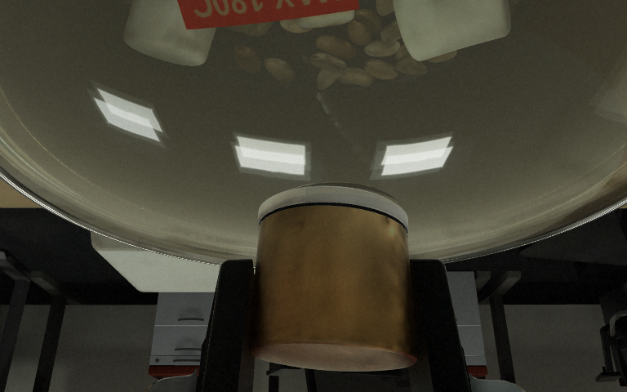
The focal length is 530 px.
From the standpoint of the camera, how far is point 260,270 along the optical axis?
0.369 feet

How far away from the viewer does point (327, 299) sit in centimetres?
10.1

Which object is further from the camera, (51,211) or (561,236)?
(561,236)

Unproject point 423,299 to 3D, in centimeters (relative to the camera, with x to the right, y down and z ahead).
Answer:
(2.2, 2.1, 10.7)

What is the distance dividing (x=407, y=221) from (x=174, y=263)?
19.8 centimetres

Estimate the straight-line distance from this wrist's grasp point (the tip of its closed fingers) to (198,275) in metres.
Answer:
0.201

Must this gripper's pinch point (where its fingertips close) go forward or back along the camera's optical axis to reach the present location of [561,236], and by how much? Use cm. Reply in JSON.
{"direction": "forward", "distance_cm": 37.6}

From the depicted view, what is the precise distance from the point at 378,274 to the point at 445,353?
19mm

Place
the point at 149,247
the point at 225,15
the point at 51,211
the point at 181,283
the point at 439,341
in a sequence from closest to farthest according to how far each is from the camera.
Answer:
the point at 225,15
the point at 439,341
the point at 51,211
the point at 149,247
the point at 181,283

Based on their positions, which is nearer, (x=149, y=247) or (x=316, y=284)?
(x=316, y=284)

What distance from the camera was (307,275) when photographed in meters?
0.104

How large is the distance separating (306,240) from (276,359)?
1.07 inches

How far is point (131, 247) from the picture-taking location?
275 millimetres

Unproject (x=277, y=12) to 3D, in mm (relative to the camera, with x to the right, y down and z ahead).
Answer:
(-5, -26, 76)

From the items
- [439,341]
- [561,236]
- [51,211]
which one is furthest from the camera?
[561,236]

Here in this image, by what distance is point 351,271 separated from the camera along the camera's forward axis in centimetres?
10.3

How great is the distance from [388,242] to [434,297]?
0.014 m

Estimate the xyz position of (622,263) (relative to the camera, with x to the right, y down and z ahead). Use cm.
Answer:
(33.3, 7.3, 57.4)

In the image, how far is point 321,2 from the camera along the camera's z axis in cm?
7.4

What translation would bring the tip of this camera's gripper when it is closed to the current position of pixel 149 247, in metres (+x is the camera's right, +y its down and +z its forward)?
(-0.060, -0.002, 0.059)

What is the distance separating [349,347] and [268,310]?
0.018m

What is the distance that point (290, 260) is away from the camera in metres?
0.107

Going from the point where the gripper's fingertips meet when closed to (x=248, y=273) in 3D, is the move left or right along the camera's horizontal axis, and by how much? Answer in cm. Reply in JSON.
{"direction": "left", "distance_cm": 1.8}

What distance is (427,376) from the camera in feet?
0.323

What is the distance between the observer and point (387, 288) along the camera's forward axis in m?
0.105

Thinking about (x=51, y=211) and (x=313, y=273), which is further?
(x=51, y=211)
